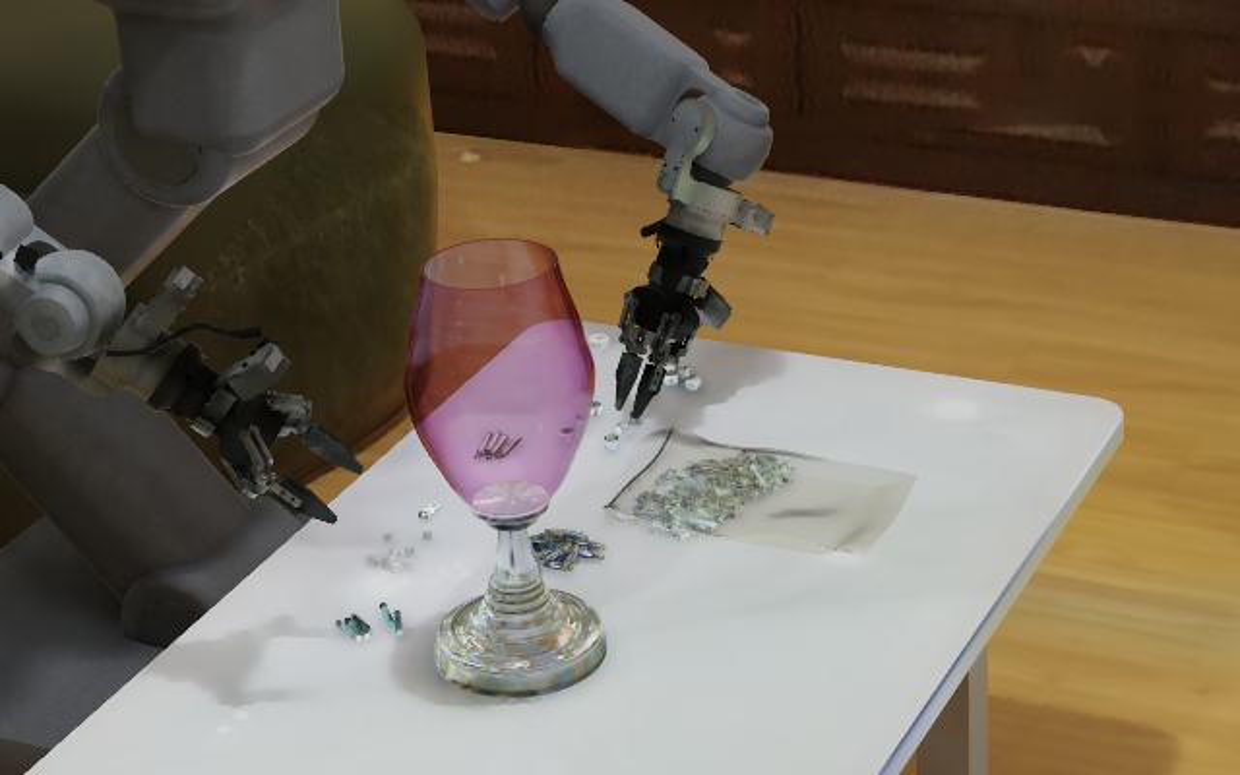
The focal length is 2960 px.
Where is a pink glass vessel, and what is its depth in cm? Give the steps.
Location: (485, 355)
Endpoints: (493, 238), (513, 699)
Apparent size = √((513 - 493)² + (699 - 238)²) = 461 px
Actual size ≈ 41.0 cm
Distance = focal length × actual size / apparent size = 2960 × 41.0 / 461 = 263.3 cm
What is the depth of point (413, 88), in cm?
401.1
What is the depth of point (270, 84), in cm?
283.1
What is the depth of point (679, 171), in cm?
300.7
